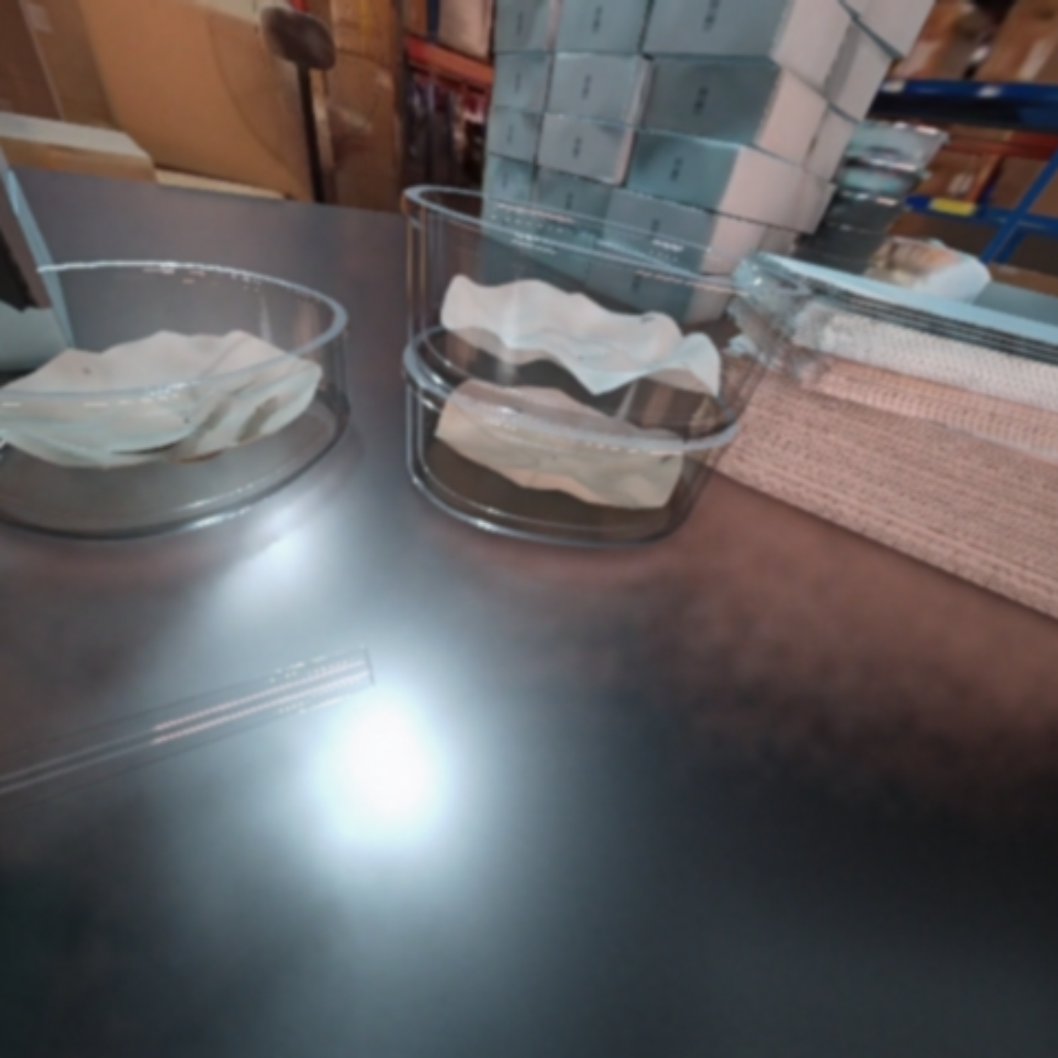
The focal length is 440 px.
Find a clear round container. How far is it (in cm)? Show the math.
Pixel: (633, 360)
Endpoints: (408, 280), (766, 369)
Apparent span = sqrt((766 - 408)^2 + (369 - 280)^2) = 369 px
Real span ≈ 13.6 cm
Depth = focal length * real span / apparent span = 440 * 13.6 / 369 = 16.2 cm
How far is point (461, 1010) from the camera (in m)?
0.09
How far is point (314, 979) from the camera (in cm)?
9.1
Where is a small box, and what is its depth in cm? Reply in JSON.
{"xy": [717, 168], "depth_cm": 52.8}
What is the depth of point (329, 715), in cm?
13.2
